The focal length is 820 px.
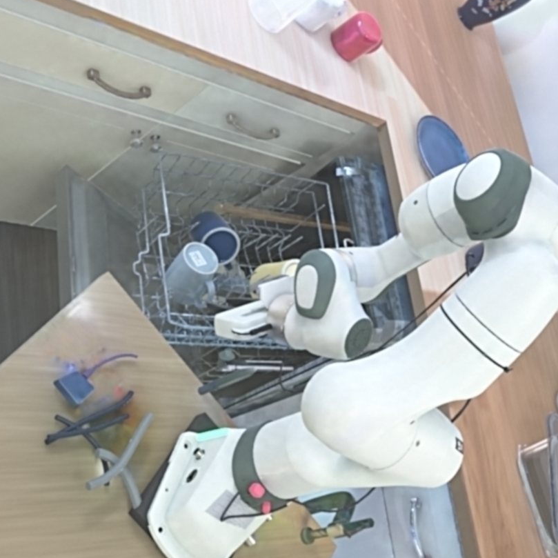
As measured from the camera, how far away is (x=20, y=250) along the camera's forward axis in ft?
6.883

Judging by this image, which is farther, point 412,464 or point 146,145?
point 146,145

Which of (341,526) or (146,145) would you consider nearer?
(341,526)

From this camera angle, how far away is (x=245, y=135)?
5.817 feet

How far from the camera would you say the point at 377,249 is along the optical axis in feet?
4.537

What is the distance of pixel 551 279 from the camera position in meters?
0.951

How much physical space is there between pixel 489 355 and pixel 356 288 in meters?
0.387

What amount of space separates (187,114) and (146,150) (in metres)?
0.159

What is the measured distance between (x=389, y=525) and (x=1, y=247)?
45.82 inches

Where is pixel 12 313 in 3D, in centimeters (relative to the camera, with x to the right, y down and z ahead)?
(-65.7, 8.5, 202.2)

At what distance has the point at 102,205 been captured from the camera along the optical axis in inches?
68.17

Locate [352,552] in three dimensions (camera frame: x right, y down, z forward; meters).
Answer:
(0.150, 0.553, 1.674)

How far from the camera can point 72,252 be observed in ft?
5.181

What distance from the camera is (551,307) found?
96.5 centimetres

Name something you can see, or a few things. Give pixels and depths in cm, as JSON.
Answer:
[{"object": "drawer", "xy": [283, 127], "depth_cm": 177.0}, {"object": "light brown bar", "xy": [218, 208], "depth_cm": 177.0}, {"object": "mug", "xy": [186, 289], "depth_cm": 156.4}, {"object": "dishwasher rack", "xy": [222, 280], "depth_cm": 175.0}]

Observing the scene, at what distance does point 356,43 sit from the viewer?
1.689m

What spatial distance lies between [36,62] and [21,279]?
79.9 centimetres

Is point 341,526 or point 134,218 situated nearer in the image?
point 341,526
